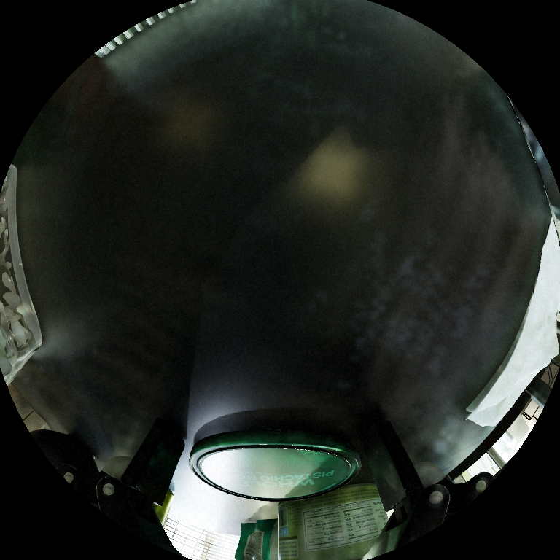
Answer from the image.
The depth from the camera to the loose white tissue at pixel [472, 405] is 3 inches.
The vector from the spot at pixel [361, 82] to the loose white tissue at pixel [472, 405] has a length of 7 inches.
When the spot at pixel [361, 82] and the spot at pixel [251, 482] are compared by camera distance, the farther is the spot at pixel [251, 482].
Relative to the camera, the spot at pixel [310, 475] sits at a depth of 3 inches.
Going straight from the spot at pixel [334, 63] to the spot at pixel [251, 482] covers 7 inches.
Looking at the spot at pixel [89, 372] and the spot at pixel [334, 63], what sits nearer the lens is the spot at pixel [334, 63].
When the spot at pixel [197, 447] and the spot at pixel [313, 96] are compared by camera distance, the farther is the spot at pixel [197, 447].
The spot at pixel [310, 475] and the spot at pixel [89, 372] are 5 inches apart.
